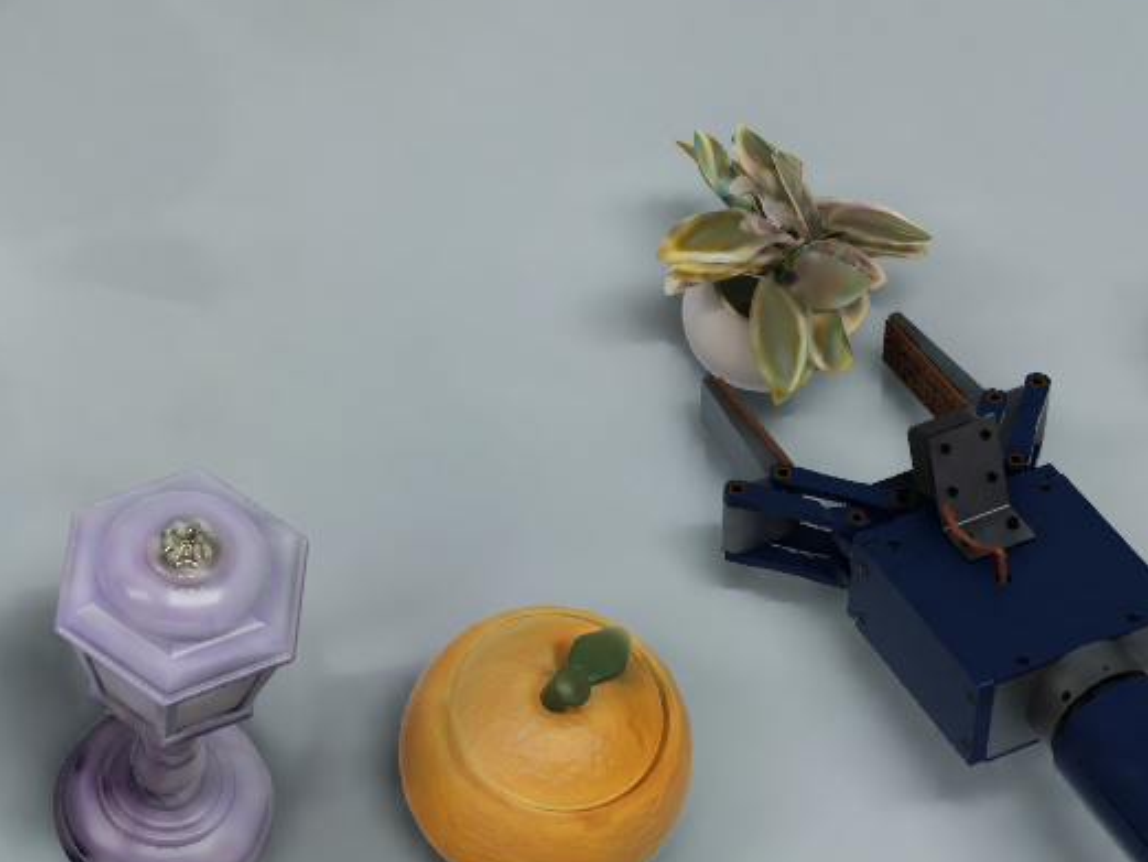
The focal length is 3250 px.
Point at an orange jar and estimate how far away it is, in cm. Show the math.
Pixel: (631, 823)
Edge pixels: (398, 751), (693, 751)
Span in pixels = 693 - 398 = 295 px
Actual span ≈ 9.9 cm
Depth = focal length × actual span / span in pixels = 3250 × 9.9 / 295 = 109.1 cm
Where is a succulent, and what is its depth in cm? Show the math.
Pixel: (805, 285)
Edge pixels: (704, 365), (807, 187)
Span in pixels = √((807 - 704)² + (365 - 187)²) = 206 px
Actual span ≈ 7.8 cm
Depth = focal length × actual span / span in pixels = 3250 × 7.8 / 206 = 123.1 cm
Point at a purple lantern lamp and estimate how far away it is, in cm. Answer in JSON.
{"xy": [168, 832], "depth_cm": 108.9}
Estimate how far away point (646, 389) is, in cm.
122.6
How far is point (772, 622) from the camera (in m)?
1.18
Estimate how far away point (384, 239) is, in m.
1.25
